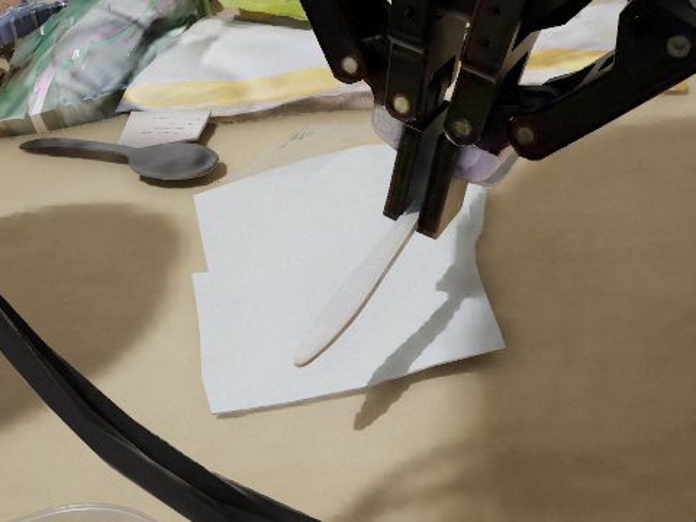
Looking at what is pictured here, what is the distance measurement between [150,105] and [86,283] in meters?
0.157

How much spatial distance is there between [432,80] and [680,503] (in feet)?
0.448

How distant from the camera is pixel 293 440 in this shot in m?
0.271

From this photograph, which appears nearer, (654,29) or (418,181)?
(654,29)

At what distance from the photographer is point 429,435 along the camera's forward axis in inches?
10.49

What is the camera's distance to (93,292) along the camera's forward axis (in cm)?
35.3

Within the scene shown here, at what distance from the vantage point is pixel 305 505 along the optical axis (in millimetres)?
249

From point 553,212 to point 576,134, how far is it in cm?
12.7

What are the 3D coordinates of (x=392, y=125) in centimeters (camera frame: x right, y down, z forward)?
(1.4, -4.2, 27.7)

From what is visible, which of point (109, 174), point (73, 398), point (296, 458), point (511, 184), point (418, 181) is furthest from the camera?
point (109, 174)

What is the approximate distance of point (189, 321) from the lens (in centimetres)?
32.9

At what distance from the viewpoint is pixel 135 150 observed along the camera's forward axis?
44.4 centimetres

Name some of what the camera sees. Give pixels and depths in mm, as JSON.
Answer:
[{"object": "dark grey spoon", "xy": [196, 155], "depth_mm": 438}, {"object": "utensil", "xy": [369, 280], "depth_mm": 268}]

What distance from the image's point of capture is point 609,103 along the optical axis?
23.2cm

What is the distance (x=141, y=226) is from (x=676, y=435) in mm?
238

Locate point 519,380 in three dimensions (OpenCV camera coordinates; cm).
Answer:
(5.3, 3.7, 28.3)

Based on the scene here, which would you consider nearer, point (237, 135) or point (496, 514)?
point (496, 514)

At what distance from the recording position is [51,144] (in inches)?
18.39
